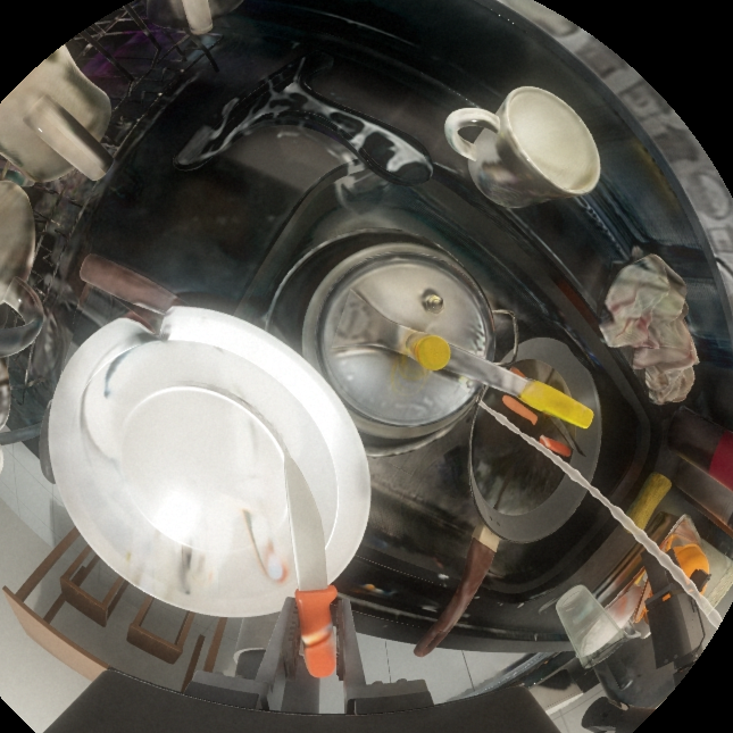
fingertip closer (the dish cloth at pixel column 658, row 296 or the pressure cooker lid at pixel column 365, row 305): pressure cooker lid
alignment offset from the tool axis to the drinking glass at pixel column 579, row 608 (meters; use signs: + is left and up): (-0.370, -0.193)
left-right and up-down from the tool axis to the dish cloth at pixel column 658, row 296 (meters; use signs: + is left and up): (-0.290, 0.201)
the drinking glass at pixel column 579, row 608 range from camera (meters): 0.276
